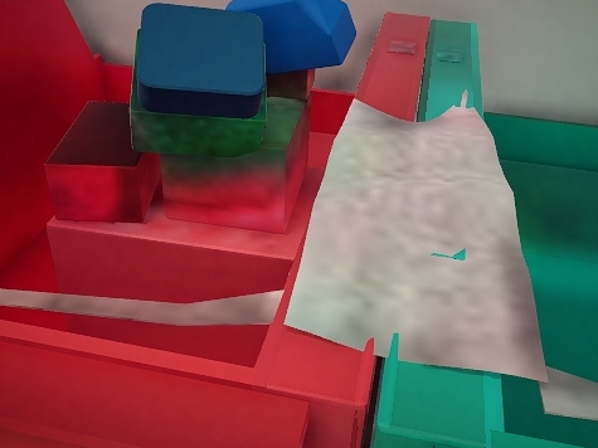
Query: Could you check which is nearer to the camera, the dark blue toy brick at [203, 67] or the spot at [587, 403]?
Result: the spot at [587, 403]
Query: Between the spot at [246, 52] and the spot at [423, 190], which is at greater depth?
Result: the spot at [246, 52]
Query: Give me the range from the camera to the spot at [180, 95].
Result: 11.7 cm
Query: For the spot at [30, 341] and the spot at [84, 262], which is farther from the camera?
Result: the spot at [84, 262]
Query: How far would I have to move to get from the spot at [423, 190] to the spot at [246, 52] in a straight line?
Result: 4.8 cm
